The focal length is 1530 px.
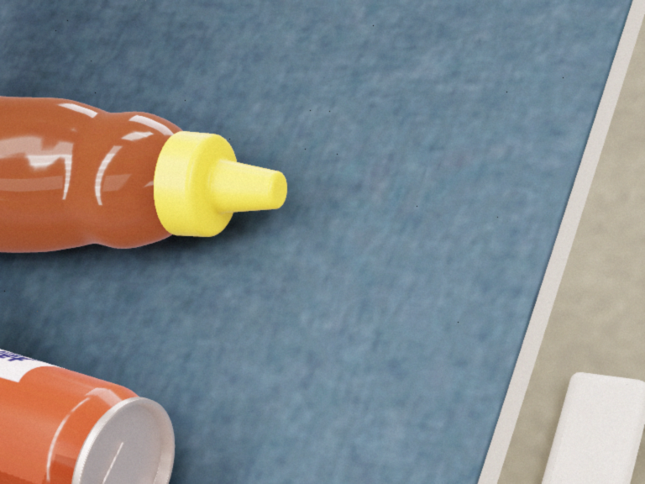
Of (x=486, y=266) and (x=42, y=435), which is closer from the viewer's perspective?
(x=42, y=435)

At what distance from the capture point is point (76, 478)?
1.647 ft

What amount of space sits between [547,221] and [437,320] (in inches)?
2.18

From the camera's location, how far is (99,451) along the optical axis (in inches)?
20.22

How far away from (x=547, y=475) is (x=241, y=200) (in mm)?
784

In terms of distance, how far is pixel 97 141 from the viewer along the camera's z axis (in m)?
0.596

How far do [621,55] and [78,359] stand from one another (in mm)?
248

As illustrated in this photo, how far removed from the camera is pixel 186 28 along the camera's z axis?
0.688 meters

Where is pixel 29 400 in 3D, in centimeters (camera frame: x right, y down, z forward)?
(-10.0, 5.4, 52.0)

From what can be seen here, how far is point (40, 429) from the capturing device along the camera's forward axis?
1.678ft

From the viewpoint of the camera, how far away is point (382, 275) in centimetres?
57.2

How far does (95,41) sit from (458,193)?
0.211 m

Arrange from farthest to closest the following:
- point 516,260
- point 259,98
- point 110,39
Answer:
point 110,39 → point 259,98 → point 516,260

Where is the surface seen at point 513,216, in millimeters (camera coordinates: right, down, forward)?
(71, -10, 568)

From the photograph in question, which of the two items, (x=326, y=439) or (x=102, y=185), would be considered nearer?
(x=326, y=439)

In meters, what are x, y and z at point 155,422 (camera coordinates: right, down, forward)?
(-0.059, 0.063, 0.539)

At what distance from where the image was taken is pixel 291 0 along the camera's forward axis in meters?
0.675

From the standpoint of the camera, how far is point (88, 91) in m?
0.685

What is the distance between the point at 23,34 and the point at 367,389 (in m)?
0.281

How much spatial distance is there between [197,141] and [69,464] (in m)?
0.142

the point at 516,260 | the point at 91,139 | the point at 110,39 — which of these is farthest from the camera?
the point at 110,39

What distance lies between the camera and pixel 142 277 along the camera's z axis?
611 millimetres

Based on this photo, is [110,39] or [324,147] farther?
[110,39]
